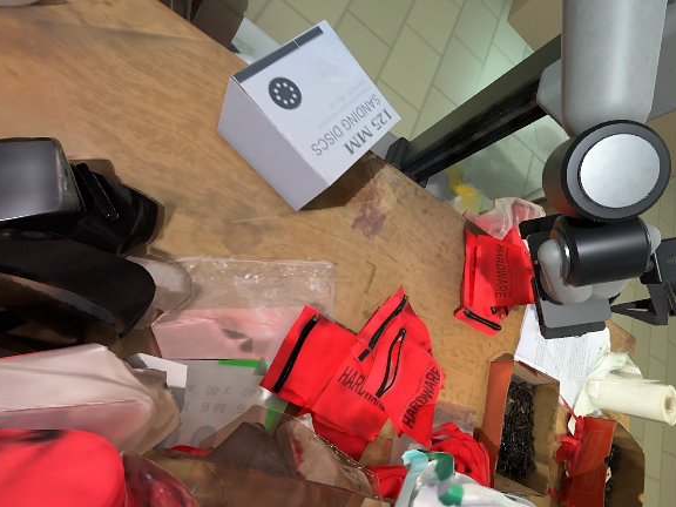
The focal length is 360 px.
[request] What is the depth value of the red pouch at (416,392)?
[reply] About 50.6 cm
[request] Width across the product box at (311,110), please.
[reply] About 20.0 cm
[request] What's the camera's distance to the clear plastic bag at (235,296)?
[reply] About 46.6 cm
